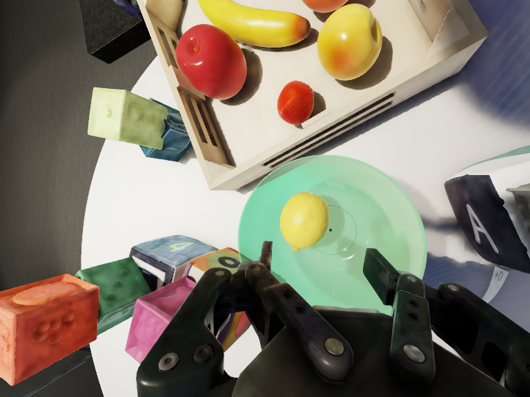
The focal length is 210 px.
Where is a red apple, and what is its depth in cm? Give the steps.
Pixel: (200, 65)
Opposite edges: (190, 83), (234, 39)
Span in the image = sqrt((234 - 190)^2 + (83 - 39)^2) = 62 px
Real span ≈ 7.1 cm
Depth = focal length * real span / span in the image = 210 * 7.1 / 62 = 24.0 cm
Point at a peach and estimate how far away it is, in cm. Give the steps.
Pixel: (349, 56)
Opposite edges: (327, 20), (372, 65)
Span in the image = sqrt((372 - 327)^2 + (65 - 20)^2) = 64 px
Real span ≈ 5.8 cm
Depth = focal length * real span / span in the image = 210 * 5.8 / 64 = 19.0 cm
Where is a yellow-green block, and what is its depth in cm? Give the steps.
Pixel: (107, 120)
Opposite edges: (123, 141), (133, 93)
Span in the image = sqrt((133 - 123)^2 + (141 - 93)^2) = 49 px
Real span ≈ 5.3 cm
Depth = focal length * real span / span in the image = 210 * 5.3 / 49 = 22.7 cm
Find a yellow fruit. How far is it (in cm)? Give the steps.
Pixel: (310, 225)
Opposite edges: (296, 193), (313, 246)
Span in the image = sqrt((313 - 296)^2 + (246 - 193)^2) = 56 px
Real span ≈ 5.7 cm
Depth = focal length * real span / span in the image = 210 * 5.7 / 56 = 21.4 cm
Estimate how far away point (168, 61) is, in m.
0.27
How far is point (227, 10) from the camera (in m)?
0.25
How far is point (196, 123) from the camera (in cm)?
27.8
